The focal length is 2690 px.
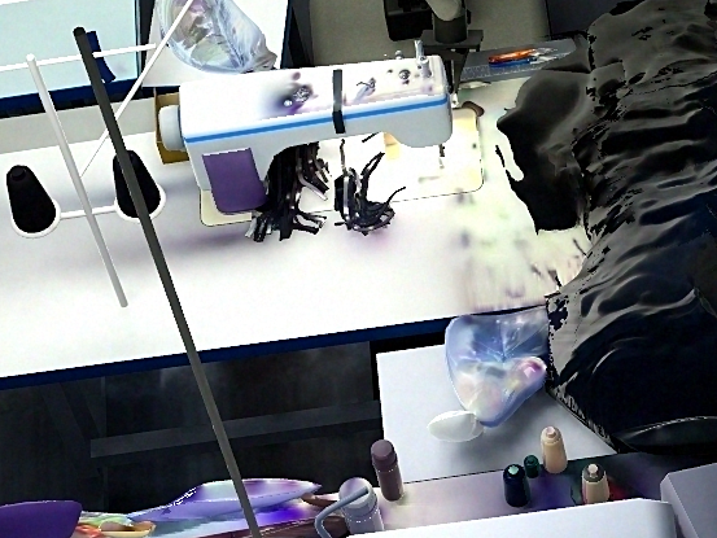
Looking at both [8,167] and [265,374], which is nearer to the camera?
[8,167]

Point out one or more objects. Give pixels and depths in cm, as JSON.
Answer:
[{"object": "small beige tapered cylinder", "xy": [591, 493], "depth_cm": 403.7}, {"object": "translucent bluish plastic bag", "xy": [495, 379], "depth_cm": 416.9}, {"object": "heaped black garment", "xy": [670, 351], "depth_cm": 409.9}, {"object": "white sewing machine", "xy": [298, 103], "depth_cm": 432.4}]

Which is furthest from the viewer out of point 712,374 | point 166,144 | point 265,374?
point 265,374

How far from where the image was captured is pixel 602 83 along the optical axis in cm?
448.4

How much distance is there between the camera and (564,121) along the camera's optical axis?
14.730 ft

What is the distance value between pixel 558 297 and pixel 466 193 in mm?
283

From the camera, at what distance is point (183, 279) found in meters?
4.430

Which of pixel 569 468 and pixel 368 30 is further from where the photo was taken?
pixel 368 30

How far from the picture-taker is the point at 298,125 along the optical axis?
4.328 metres

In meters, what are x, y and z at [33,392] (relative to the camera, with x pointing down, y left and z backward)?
(0.240, 0.635, -5.254)

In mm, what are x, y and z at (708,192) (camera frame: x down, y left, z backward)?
(-120, -549, -4225)

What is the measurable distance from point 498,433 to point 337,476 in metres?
0.879

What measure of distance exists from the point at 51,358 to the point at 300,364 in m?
0.913

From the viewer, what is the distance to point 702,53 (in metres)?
4.477

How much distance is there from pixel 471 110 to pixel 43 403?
118.5 cm

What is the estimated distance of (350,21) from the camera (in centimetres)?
540.9

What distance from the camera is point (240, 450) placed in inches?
201.30

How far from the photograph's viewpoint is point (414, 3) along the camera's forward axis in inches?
208.39
